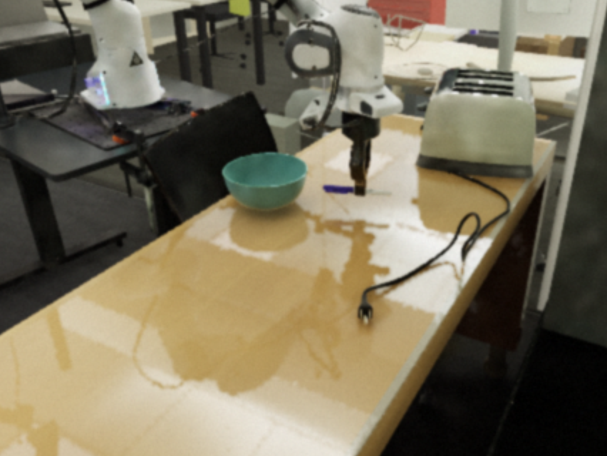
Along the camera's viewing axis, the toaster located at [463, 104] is 1.29 m out.
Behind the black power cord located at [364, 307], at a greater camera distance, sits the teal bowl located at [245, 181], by 0.40 m.
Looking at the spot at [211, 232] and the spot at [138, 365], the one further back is the spot at [211, 232].
